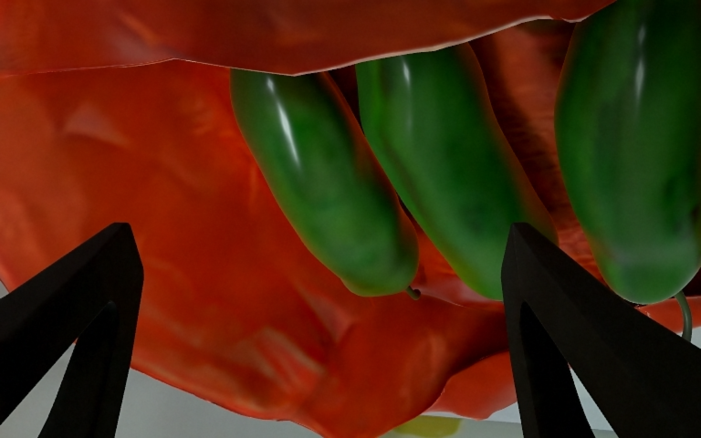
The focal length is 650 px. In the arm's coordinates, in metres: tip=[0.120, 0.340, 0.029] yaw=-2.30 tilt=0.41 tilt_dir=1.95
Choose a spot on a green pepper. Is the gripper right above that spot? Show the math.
Green pepper: at (287, 145)
Spot straight below the gripper: (369, 46)
Error right in the image ≈ -0.021 m
Error up in the image ≈ -0.036 m
Image right, in the arm's axes = (cos(yaw), sin(yaw)) = (cos(-2.30), sin(-2.30)) = (-0.666, -0.746)
Image up, in the arm's axes = (-sin(yaw), cos(yaw)) = (0.746, -0.666)
Move = error right * image right + error up * image up = -0.021 * (-0.666, -0.746) + (-0.036) * (0.746, -0.666) = (-0.013, 0.040) m
Goal = tip + move = (0.120, 0.340) + (-0.013, 0.040) = (0.107, 0.380) m
Length of the move = sqrt((-0.013)^2 + 0.040^2) = 0.042 m
Lined up (within 0.02 m)? 0.042 >= 0.02, so no
